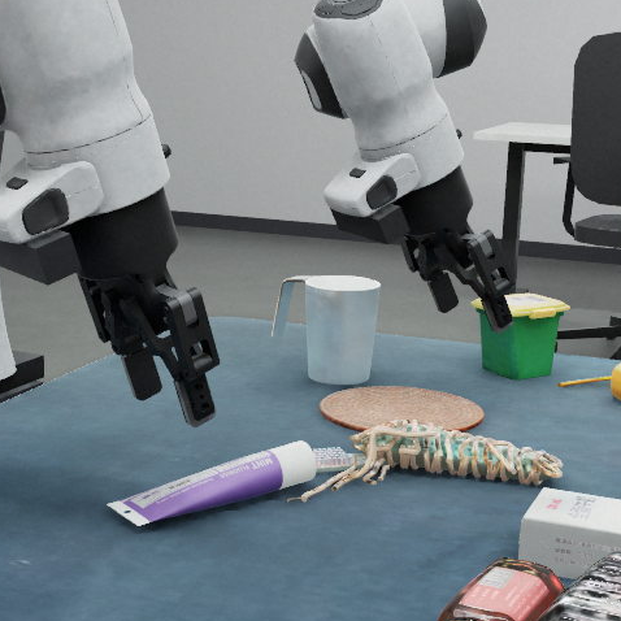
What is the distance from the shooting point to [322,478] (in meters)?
1.029

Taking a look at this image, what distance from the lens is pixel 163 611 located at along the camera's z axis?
0.781 m

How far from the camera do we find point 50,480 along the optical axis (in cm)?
100.3

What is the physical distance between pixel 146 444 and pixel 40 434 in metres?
0.097

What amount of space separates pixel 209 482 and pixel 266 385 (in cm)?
36.1

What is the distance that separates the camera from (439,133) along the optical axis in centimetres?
112.5

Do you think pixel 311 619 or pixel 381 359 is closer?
pixel 311 619

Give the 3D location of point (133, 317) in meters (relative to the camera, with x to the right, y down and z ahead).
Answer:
(-0.121, 0.005, 0.861)

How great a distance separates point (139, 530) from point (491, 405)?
0.465 m

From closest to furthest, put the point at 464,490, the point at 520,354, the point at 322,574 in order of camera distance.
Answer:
the point at 322,574 < the point at 464,490 < the point at 520,354

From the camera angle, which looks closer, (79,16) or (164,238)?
(79,16)

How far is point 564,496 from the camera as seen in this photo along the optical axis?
0.894m

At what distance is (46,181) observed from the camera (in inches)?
31.36

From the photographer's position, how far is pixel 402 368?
4.552 feet

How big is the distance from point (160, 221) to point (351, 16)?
0.331 meters

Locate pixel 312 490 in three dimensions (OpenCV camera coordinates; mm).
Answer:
(2, 141, 988)

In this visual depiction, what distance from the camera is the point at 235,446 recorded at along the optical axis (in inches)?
43.42

